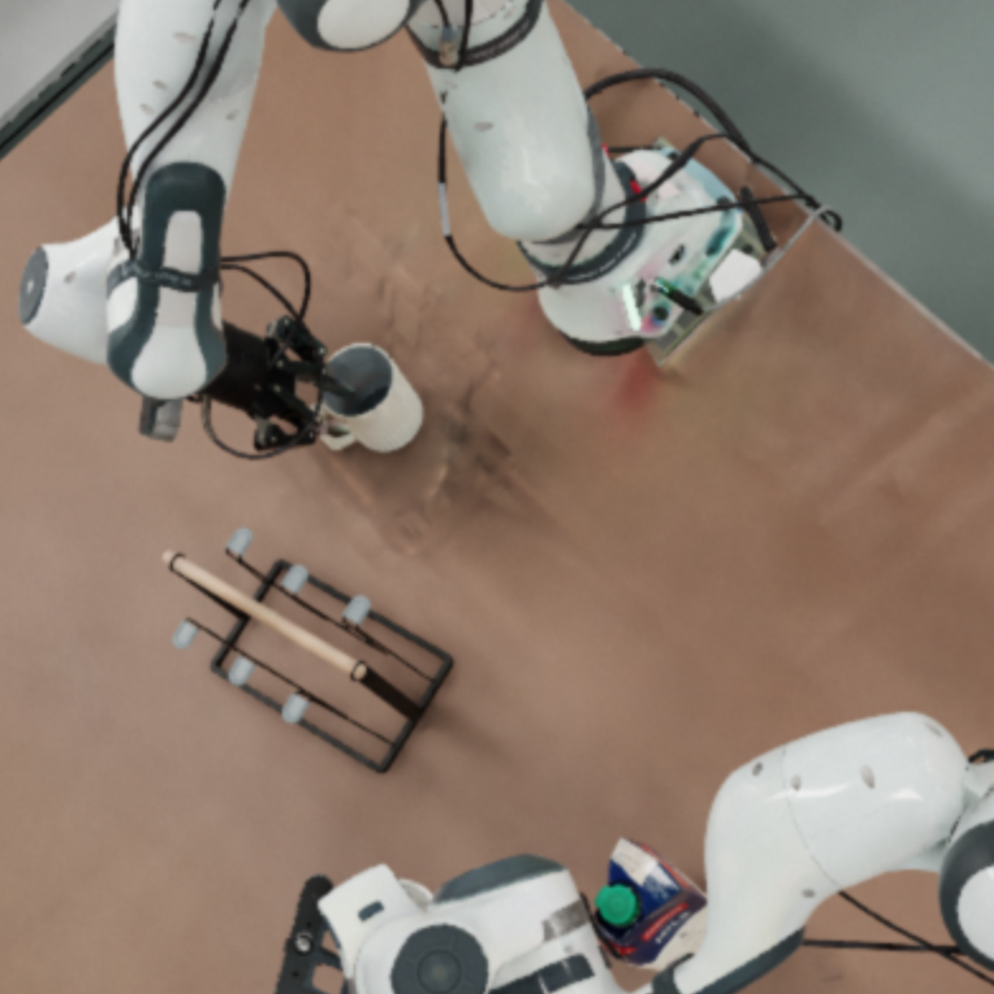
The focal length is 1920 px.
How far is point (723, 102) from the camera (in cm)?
290.0
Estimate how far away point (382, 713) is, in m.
1.90
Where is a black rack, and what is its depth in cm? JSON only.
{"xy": [298, 705], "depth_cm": 176.7}
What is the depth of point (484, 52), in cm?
150.4
